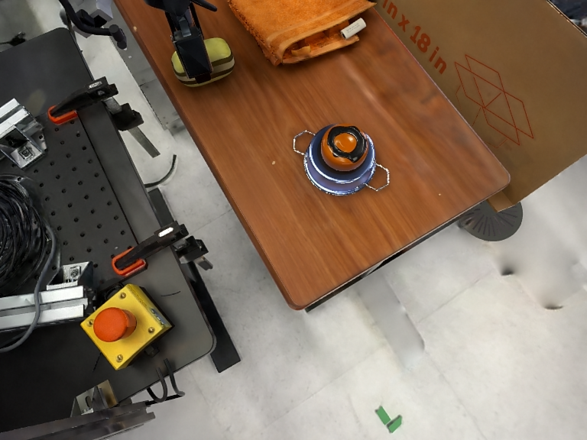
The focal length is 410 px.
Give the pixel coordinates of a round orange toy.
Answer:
[347, 146]

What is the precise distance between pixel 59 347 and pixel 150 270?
152 mm

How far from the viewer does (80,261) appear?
0.574 metres

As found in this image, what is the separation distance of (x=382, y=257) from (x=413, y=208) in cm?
8.1

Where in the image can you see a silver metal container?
[350,179]

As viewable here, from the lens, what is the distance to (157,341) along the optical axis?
21.40 inches

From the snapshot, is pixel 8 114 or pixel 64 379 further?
pixel 8 114

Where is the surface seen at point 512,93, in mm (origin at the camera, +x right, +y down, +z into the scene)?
(285, -165, 540)

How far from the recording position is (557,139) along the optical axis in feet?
1.690

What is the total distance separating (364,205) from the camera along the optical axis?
0.556 m

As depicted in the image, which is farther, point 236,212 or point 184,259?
point 184,259

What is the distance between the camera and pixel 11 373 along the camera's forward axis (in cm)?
54.3

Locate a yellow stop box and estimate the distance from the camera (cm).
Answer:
(132, 312), 50.6 cm

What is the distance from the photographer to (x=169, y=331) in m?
0.553

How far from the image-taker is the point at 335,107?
1.978ft

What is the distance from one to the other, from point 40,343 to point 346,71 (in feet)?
1.881

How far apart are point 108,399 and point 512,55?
668 mm

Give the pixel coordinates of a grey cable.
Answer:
[21, 339]

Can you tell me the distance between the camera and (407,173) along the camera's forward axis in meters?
0.570

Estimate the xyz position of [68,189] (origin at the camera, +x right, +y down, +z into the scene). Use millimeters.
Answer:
(-329, -44, 606)

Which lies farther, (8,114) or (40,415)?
(8,114)
